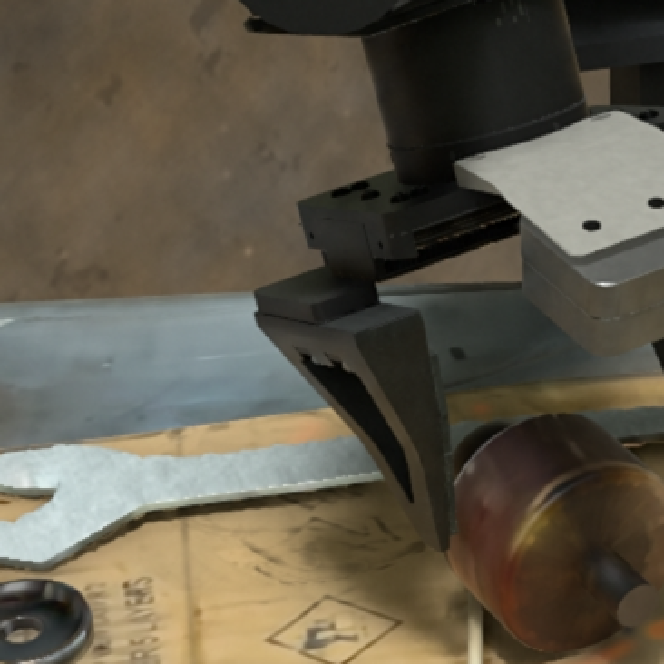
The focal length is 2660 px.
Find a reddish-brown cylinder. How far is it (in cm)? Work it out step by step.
Position in the image: (568, 537)
Edges: (482, 602), (631, 453)
Span in pixels = sqrt((631 - 482)^2 + (602 - 453)^2) = 211 px
True span: about 6.1 cm
Depth = focal length * true span / span in pixels = 2660 * 6.1 / 211 = 76.9 cm
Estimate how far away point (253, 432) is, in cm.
89.4
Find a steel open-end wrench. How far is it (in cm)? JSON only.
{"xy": [129, 490], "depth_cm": 85.3}
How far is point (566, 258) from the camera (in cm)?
67.1
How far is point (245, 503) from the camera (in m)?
0.861
